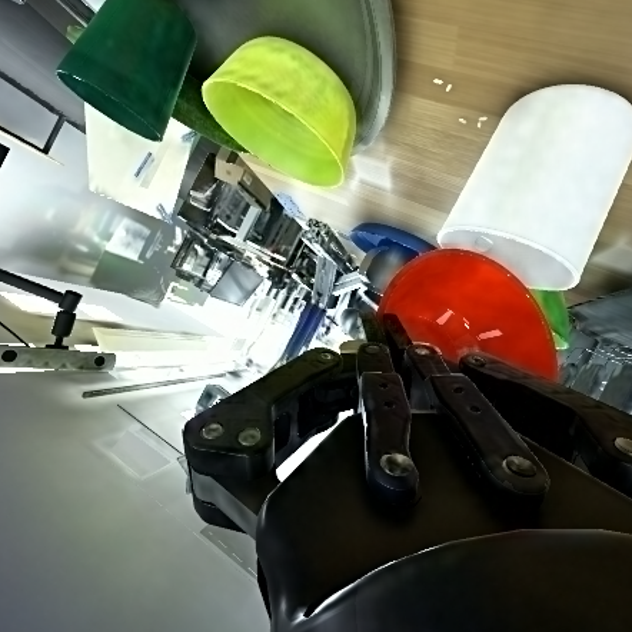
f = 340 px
Question: Camera-to-white cup located at (544, 143) range?
Answer: In this image, the depth of the white cup located at (544, 143) is roughly 15.3cm.

Question: camera to the dark green cup located at (129, 83) distance pls
Answer: The dark green cup located at (129, 83) has a depth from the camera of 22.4cm.

Question: Distance between the yellow bowl located at (246, 92) and the dark green cup located at (129, 83) please
Answer: The vector from the yellow bowl located at (246, 92) to the dark green cup located at (129, 83) has a length of 8.9cm.

Question: Please tell me the depth of the yellow bowl located at (246, 92) as seen from the camera.
Answer: The distance between the camera and the yellow bowl located at (246, 92) comes out to 27.2cm.

